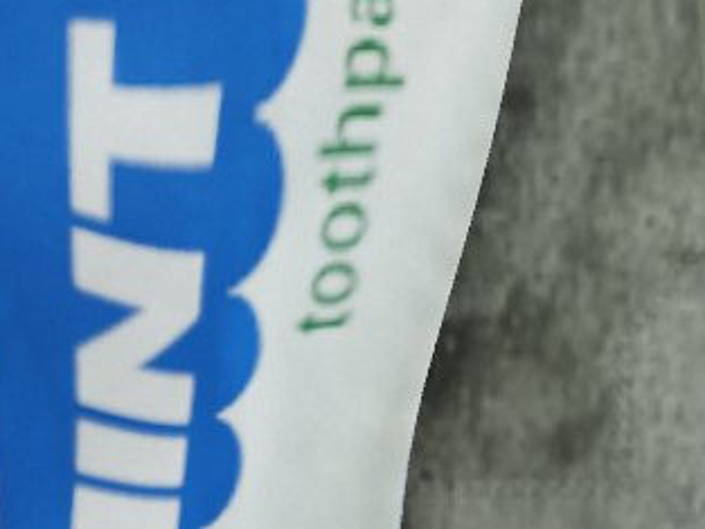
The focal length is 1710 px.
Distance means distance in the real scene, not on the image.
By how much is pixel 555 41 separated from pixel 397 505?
4.2 cm

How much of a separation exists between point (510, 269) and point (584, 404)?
14 mm

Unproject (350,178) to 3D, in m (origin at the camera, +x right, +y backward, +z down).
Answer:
(0.000, -0.112, -0.006)

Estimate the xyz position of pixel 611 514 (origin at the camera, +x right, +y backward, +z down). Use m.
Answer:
(0.023, -0.152, 0.022)

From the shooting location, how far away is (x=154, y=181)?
11.3 cm

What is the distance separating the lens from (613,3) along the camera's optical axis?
13.8 cm

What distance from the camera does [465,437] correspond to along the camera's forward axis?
0.492 ft

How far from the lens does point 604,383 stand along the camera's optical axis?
149 millimetres

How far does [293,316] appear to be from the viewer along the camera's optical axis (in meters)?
0.113

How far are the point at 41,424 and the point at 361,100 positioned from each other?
3.3cm

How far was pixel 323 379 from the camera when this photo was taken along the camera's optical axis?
11.4 cm

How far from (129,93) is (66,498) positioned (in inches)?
1.16

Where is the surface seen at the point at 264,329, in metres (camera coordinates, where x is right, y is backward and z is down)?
(-0.006, -0.113, 0.004)

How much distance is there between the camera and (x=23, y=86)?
11.6cm

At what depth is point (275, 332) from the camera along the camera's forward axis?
4.44 inches

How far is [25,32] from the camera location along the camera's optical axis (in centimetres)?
11.6
